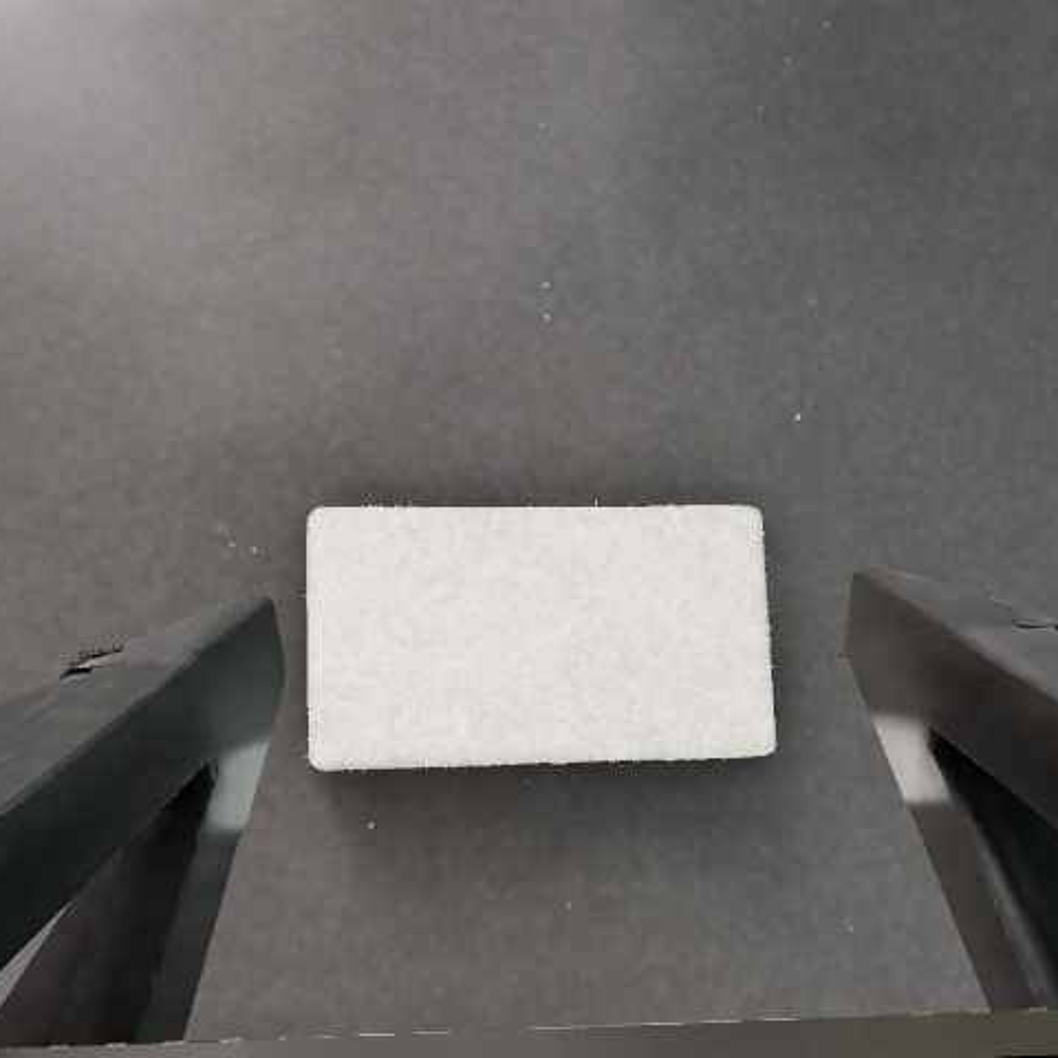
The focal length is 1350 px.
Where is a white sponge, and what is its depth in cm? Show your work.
Location: (607, 585)
Edges: (306, 638), (768, 627)
Size in the image = √((768 - 306)² + (638 - 627)²) = 462 px
True size ≈ 10.5 cm
Distance = focal length × true size / size in the image = 1350 × 10.5 / 462 = 30.7 cm
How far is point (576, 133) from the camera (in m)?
0.357
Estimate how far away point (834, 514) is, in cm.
35.2
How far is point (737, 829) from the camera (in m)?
0.334
